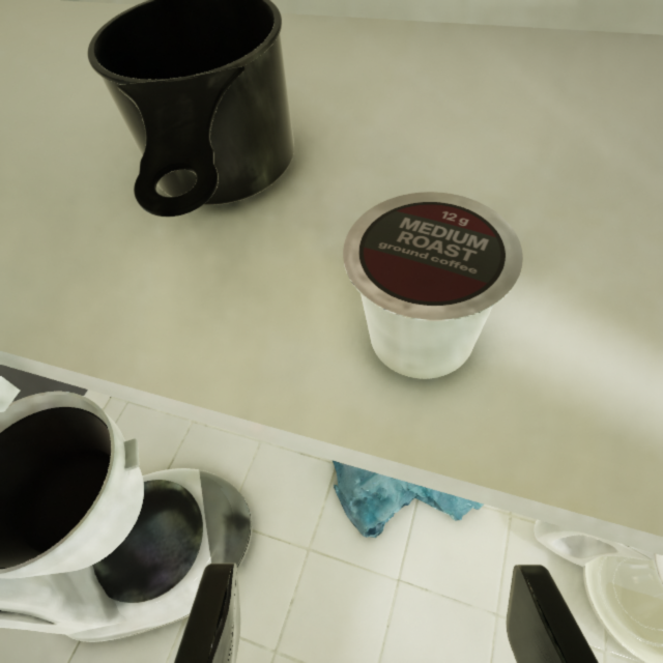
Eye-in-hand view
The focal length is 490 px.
Does the extended centerline of the gripper come within 3 cm of the small coffee pod?
a. Yes
b. No
b. No
On which side, left or right, of the fingers is the black scoop at (212, 66)?
a. right
b. left
b. left
What is the forward (approach-axis) distance from the jaw tips to the small coffee pod?
a. 2.5 cm
b. 1.4 cm
c. 4.5 cm
d. 8.1 cm
a. 2.5 cm
For the fingers to point straight at the spot at (257, 430), how much horizontal and vertical travel is needed?
a. left: 3.6 cm, up: 1.1 cm
b. right: 3.6 cm, up: 1.1 cm
a. left: 3.6 cm, up: 1.1 cm
How far should I advance the hand so its fingertips are level with the black scoop at (212, 66)?
a. 7.9 cm
b. 37.1 cm
c. 3.6 cm
d. 17.1 cm
d. 17.1 cm
What tool-frame translation puts the tip on the spot at (108, 34)?
a. left: 10.3 cm, up: 15.0 cm, forward: 13.4 cm
b. right: 10.3 cm, up: 15.0 cm, forward: 13.4 cm
c. right: 10.3 cm, down: 15.0 cm, forward: 13.4 cm
d. left: 10.3 cm, down: 15.0 cm, forward: 13.4 cm
a. left: 10.3 cm, up: 15.0 cm, forward: 13.4 cm
What is the remaining forward travel for the fingers to reach the spot at (257, 430)?
a. 18.8 cm
b. 12.3 cm
c. 5.3 cm
d. 8.1 cm
c. 5.3 cm
Please report the up or down distance, in the wrist camera image, between the gripper's pointing line and the black scoop at (212, 66).
a. down: 14.5 cm
b. up: 14.5 cm
b. up: 14.5 cm
